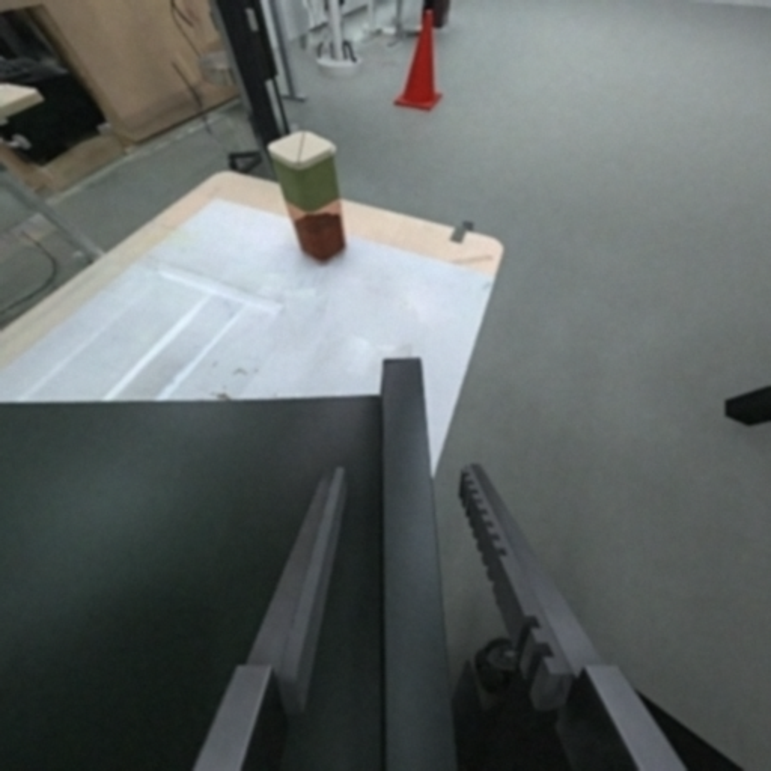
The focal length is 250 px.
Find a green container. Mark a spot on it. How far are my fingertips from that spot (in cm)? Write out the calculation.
Where the fingertips would meet: at (403, 480), depth: about 9.4 cm
Green container: at (306, 187), depth: about 29.1 cm
Ahead = object depth - fingertip depth = 29.1 - 9.4 = 19.7 cm
Right of the fingertips: about -9.7 cm
Down from the fingertips: about -26.1 cm
Total distance = sqrt(ahead^2 + right^2 + down^2) = sqrt(19.7^2 + (-9.7)^2 + (-26.1)^2) = 34.1 cm
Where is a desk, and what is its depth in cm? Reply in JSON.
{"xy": [21, 199], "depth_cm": 101.5}
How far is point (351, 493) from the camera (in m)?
0.103
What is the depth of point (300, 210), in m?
0.316
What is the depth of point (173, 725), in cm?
7.5
